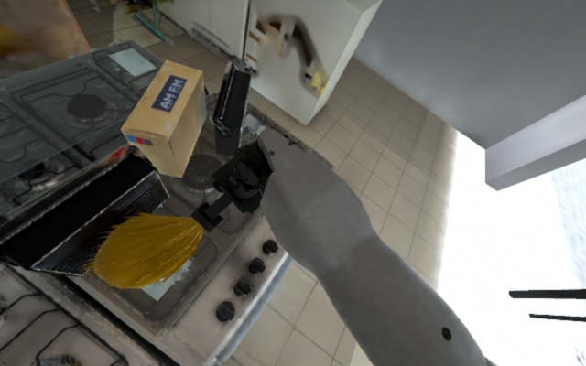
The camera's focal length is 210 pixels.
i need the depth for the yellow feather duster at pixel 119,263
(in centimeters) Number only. 32.7
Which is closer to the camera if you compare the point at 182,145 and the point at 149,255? point at 149,255
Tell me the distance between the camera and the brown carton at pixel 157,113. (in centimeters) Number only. 44.5
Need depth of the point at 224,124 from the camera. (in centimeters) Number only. 51.3
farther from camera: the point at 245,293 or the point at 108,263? point at 245,293
